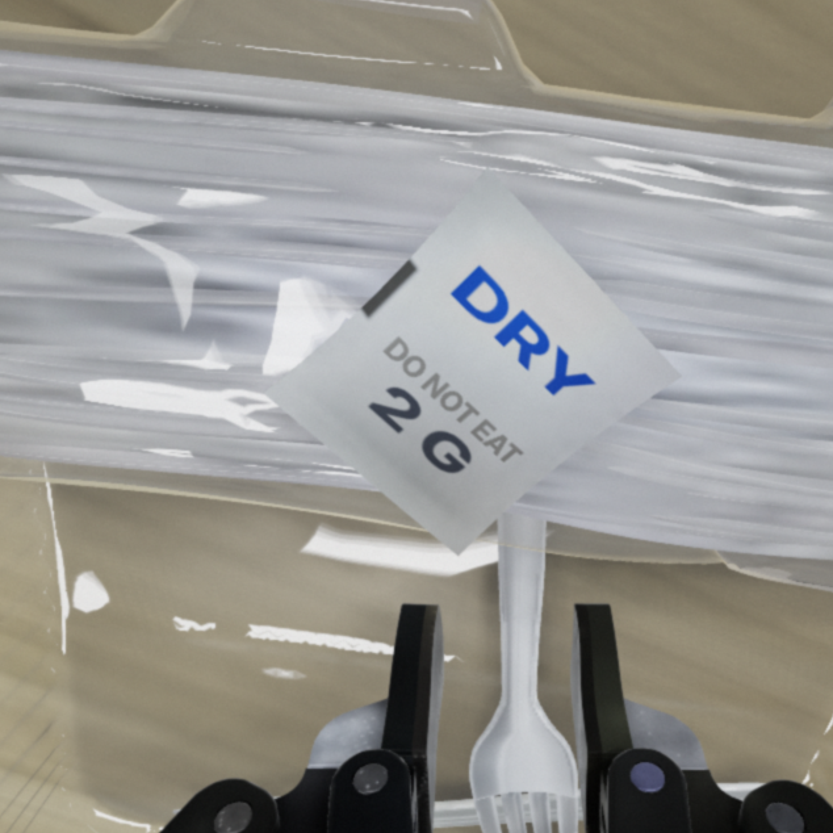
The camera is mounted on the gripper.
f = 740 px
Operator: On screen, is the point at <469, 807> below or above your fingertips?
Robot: below
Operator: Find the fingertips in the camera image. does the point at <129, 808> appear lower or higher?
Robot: lower
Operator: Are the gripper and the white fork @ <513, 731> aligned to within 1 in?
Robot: no
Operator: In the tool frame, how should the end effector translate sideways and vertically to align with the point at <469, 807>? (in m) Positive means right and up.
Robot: -0.009, -0.070
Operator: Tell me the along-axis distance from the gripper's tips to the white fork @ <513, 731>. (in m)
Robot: 0.011
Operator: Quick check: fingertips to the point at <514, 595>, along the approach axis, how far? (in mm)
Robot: 11
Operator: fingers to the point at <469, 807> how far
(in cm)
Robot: 7.2
